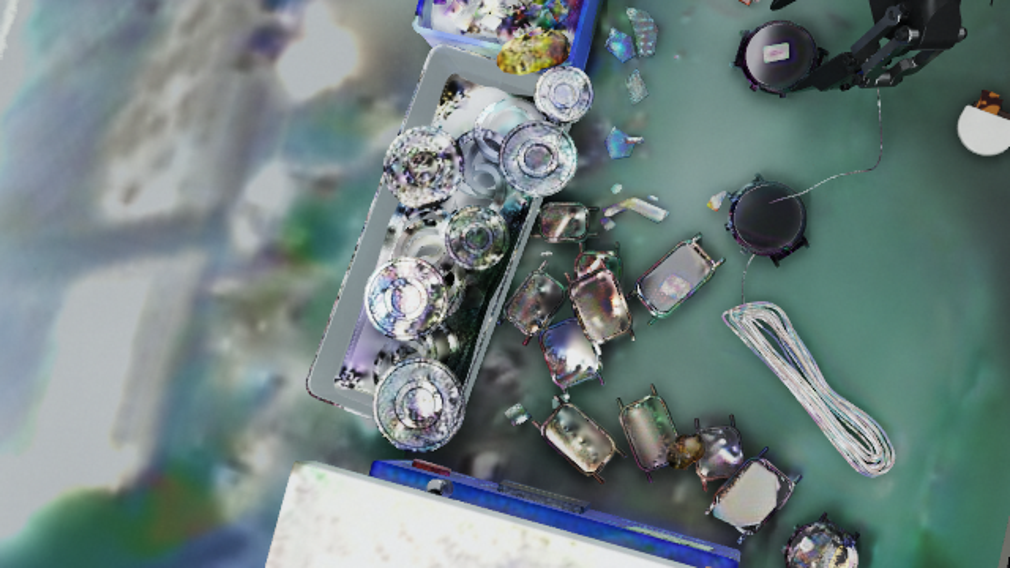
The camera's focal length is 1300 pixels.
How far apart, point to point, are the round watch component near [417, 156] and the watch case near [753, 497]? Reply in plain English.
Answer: Somewhere around 11.2 inches.
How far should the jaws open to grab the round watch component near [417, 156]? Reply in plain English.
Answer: It's about 2.0 inches across.
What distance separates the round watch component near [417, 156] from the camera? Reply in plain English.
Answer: Close to 31.1 inches.
